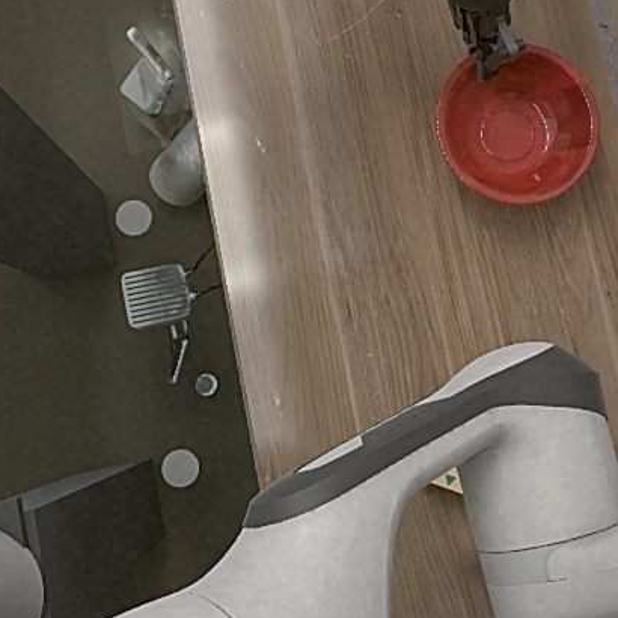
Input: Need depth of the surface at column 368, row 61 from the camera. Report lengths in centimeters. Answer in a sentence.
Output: I'd say 114.1 centimeters.
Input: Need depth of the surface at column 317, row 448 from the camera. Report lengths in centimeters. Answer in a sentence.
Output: I'd say 110.8 centimeters.
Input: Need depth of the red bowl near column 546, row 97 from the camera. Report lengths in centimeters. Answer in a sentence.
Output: I'd say 107.6 centimeters.
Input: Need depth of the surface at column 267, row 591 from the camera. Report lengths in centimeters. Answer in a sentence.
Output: I'd say 47.2 centimeters.
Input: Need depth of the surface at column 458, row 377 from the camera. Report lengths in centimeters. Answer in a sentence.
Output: I'd say 63.3 centimeters.
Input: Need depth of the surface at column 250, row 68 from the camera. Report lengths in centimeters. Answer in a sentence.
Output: I'd say 113.9 centimeters.
